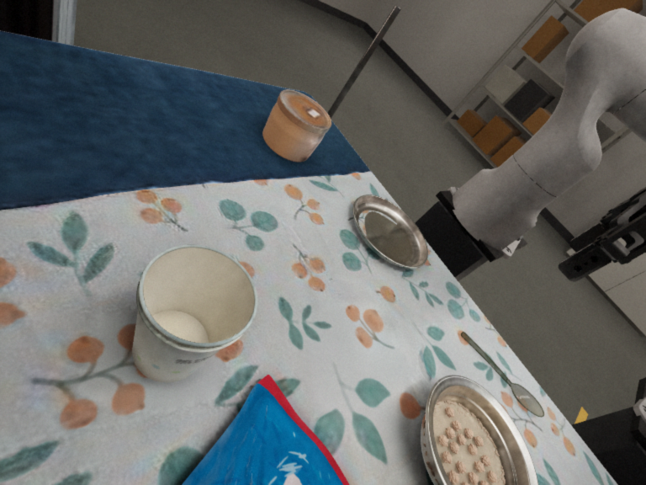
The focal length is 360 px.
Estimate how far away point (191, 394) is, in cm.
26.4
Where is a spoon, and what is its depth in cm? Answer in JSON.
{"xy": [533, 407], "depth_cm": 46.0}
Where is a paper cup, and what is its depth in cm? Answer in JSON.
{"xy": [214, 289], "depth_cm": 26.7}
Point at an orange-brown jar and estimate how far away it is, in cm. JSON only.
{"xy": [297, 140], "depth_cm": 49.7}
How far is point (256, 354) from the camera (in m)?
0.31
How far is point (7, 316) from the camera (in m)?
0.23
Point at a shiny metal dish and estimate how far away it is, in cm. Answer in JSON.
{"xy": [394, 247], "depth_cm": 53.1}
